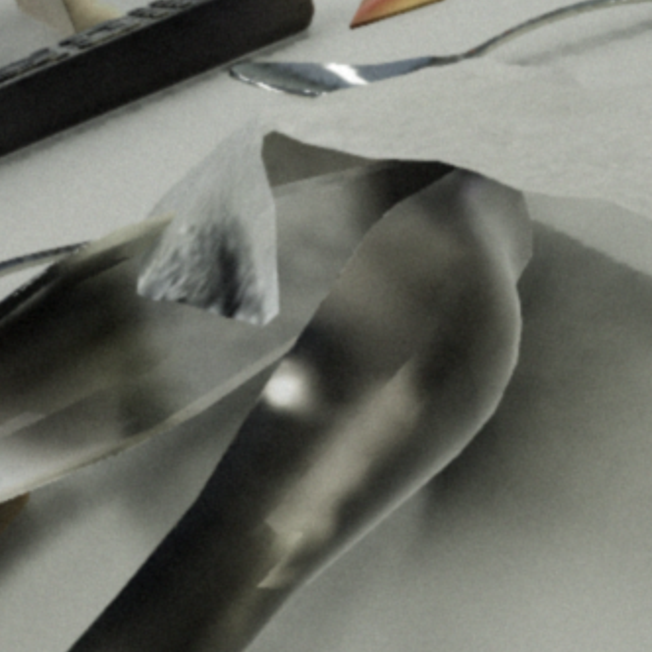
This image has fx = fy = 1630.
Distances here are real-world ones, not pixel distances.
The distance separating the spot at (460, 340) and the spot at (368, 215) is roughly 8.0 cm.
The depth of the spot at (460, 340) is 19.4 cm.
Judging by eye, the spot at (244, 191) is 20.5 cm from the camera.
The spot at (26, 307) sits 22.9 cm from the camera.
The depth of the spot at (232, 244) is 20.3 cm.
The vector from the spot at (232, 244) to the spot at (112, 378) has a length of 4.9 cm.
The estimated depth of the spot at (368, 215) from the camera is 27.0 cm.
